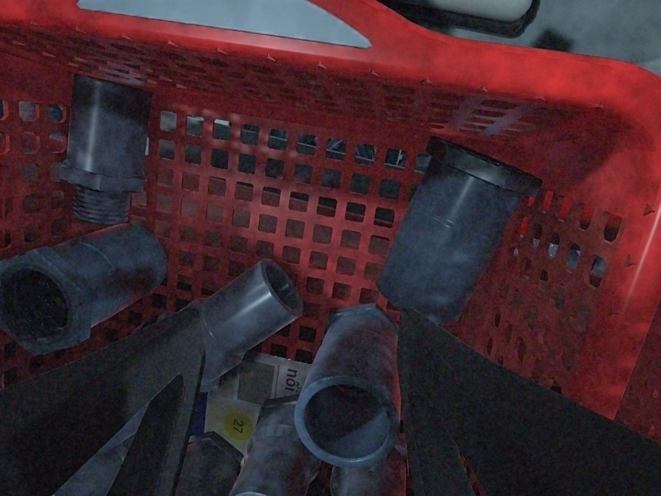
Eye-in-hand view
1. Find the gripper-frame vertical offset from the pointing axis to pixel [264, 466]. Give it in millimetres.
down by 86
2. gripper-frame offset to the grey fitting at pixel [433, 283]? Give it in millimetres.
right by 41 / down by 15 / forward by 46
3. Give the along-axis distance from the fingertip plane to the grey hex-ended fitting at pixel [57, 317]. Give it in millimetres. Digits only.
57
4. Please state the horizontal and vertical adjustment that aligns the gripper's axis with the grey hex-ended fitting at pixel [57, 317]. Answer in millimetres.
left by 96 / down by 37
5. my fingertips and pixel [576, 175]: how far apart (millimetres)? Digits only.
88
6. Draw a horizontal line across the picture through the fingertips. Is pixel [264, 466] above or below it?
below
